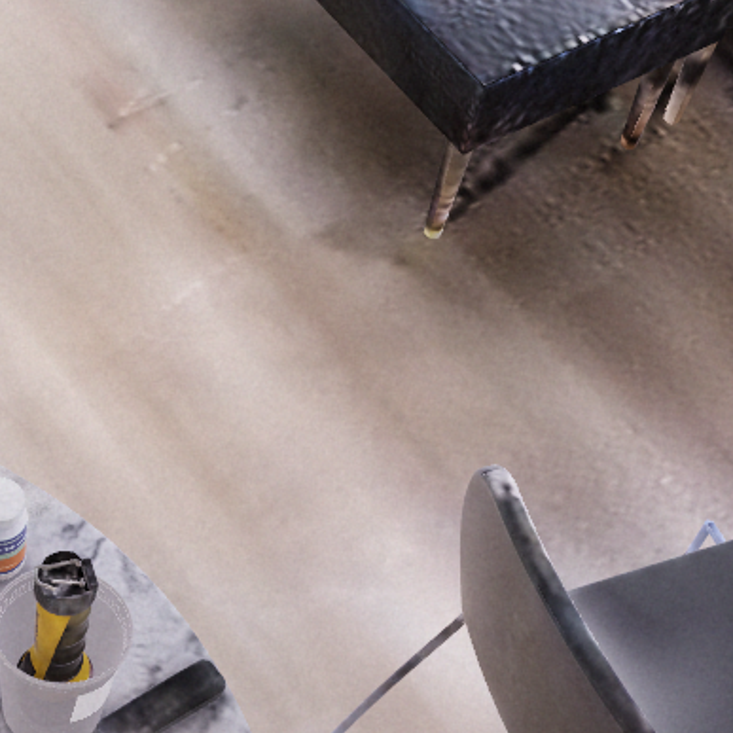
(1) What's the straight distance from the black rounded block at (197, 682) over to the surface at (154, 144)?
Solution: 1.6 meters
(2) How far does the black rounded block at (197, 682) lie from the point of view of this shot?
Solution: 1.8 meters
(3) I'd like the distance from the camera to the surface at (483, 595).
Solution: 2.1 meters
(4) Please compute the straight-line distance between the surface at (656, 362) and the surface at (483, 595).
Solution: 1.1 meters
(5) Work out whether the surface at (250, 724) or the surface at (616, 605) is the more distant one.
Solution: the surface at (250, 724)
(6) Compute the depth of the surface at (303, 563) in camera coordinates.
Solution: 2.8 meters
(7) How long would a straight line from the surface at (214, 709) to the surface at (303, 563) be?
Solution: 1.0 meters
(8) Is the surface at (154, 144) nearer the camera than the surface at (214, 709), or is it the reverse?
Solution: the surface at (214, 709)
